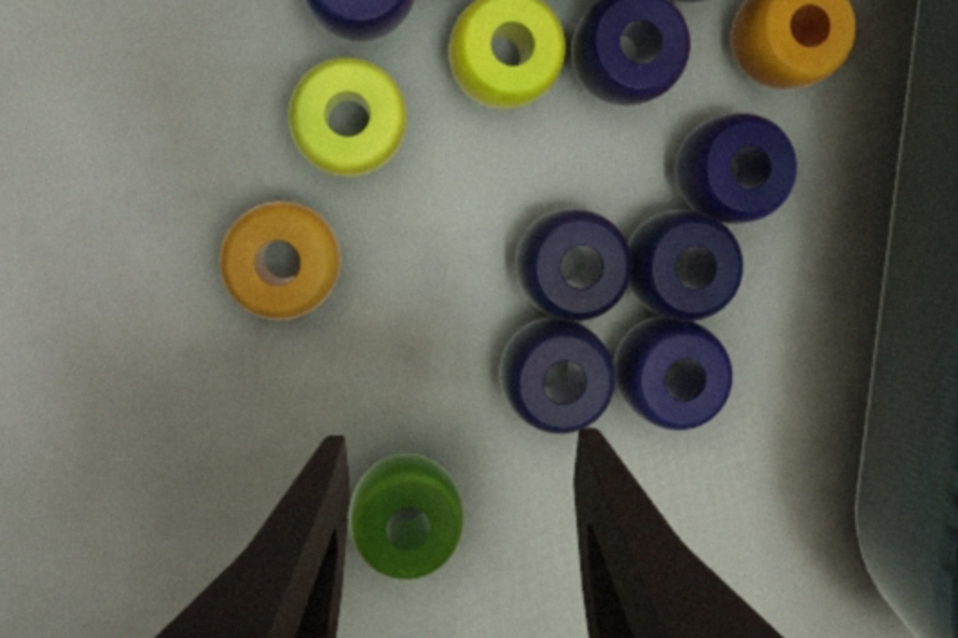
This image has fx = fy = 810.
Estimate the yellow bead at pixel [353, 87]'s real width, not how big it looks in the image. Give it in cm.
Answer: 2.8
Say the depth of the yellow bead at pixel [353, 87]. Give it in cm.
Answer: 19.0
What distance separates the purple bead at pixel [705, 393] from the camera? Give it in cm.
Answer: 20.2
